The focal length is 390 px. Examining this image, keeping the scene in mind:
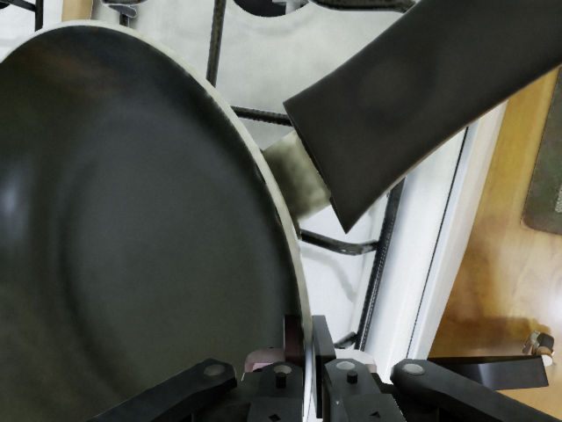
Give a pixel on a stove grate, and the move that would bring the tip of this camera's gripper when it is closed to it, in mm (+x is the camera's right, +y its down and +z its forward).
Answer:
(367, 248), offset (36, -32, 45)

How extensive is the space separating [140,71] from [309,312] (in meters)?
0.143

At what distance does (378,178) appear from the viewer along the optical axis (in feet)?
0.361

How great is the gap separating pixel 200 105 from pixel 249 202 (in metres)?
0.050

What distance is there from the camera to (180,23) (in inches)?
11.68

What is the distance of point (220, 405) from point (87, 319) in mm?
201

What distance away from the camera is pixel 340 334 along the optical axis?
259mm

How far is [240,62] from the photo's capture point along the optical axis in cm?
27.5

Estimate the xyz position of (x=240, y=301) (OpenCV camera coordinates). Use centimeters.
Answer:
(-2.1, 4.6, 20.1)

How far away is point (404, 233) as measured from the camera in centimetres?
20.8

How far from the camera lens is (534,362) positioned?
2.903 ft

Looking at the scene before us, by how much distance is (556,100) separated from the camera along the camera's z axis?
905mm

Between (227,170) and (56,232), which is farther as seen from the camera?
(56,232)

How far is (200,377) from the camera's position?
104mm

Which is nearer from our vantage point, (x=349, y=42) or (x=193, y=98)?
(x=193, y=98)

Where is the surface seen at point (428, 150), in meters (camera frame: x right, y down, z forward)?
(0.036, -0.015, 0.096)

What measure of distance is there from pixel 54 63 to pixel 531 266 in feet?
3.592
